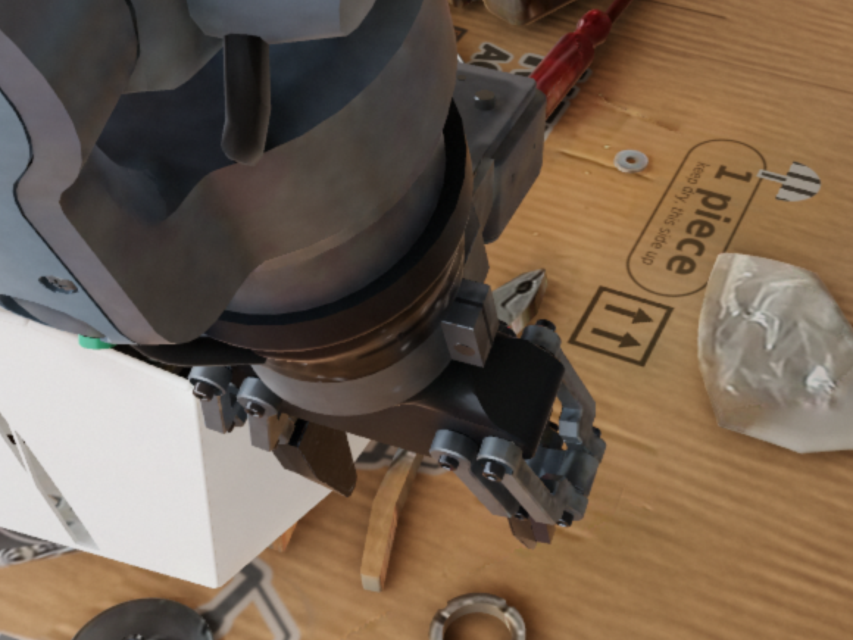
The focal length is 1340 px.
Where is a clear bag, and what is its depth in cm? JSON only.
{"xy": [800, 377], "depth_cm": 62.5}
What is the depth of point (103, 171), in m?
0.170
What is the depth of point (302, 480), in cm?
52.9
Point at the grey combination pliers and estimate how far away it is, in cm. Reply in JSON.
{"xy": [403, 481], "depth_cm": 58.3}
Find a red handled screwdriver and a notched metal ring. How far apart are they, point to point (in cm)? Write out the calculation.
Red handled screwdriver: pixel (558, 80), depth ≈ 76.3 cm
Notched metal ring: pixel (453, 612), depth ≈ 54.3 cm
Gap across the image ≈ 27.4 cm
Depth gap = 76.3 - 54.3 = 22.0 cm
Total distance = √(gap across the image² + depth gap²) = √(27.4² + 22.0²) = 35.1 cm
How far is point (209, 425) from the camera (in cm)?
36.4
